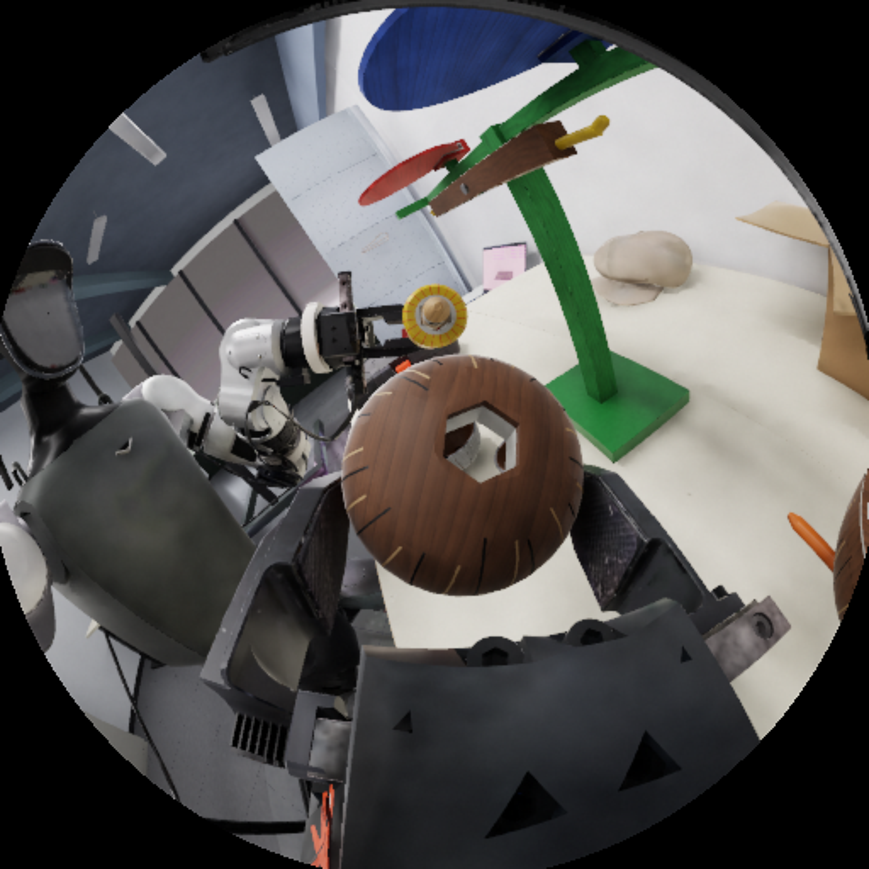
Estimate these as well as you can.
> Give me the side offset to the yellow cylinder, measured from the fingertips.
left by 7 mm
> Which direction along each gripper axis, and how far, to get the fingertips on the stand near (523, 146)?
right by 40 mm, then up by 143 mm, then forward by 64 mm
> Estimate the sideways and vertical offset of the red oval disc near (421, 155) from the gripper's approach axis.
left by 10 mm, then up by 203 mm
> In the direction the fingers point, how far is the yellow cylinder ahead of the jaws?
77 mm
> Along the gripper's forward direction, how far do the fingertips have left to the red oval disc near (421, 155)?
207 mm
